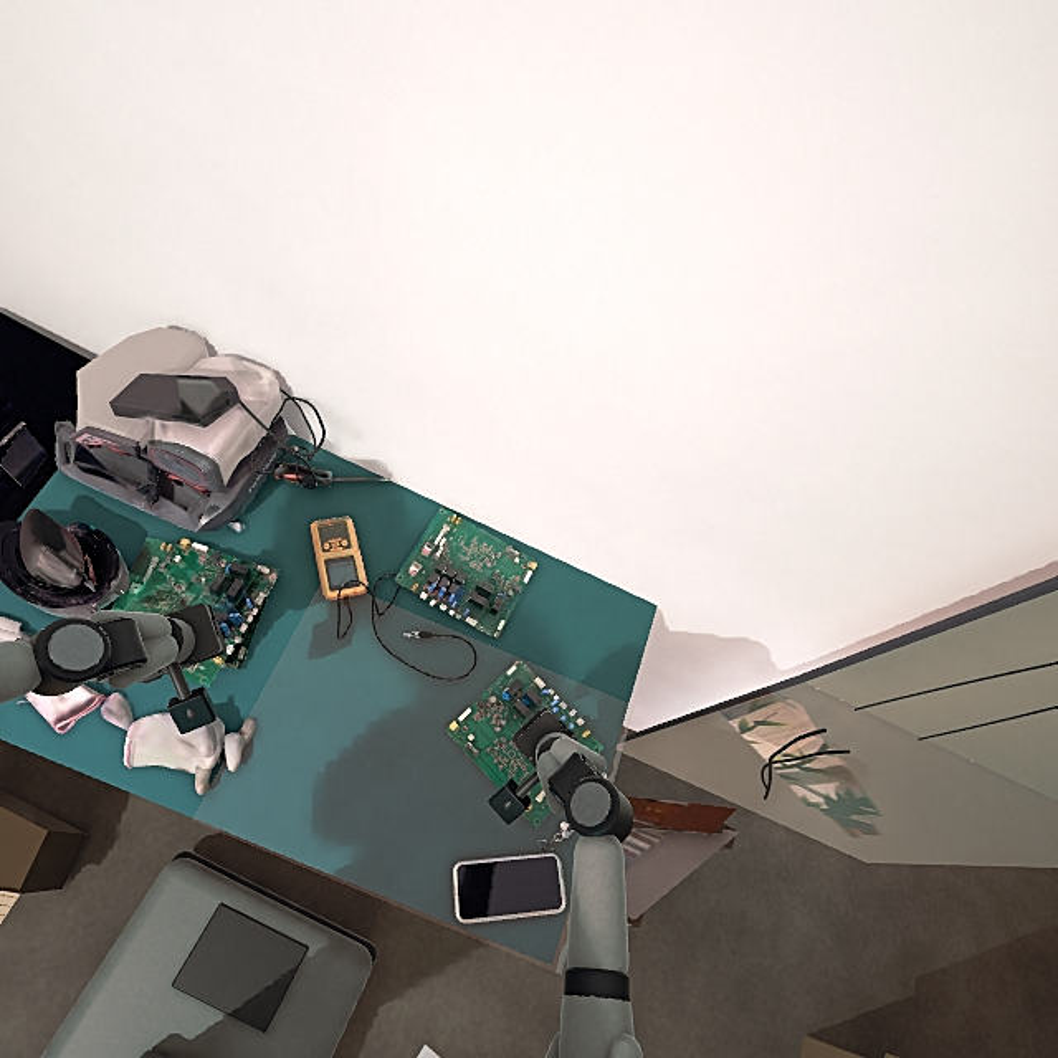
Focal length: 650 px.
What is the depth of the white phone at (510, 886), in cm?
95.7
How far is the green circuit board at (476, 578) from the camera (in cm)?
114.3
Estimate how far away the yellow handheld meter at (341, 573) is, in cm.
111.3
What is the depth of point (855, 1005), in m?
1.73
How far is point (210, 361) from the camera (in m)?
1.01
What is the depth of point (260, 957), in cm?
127.7
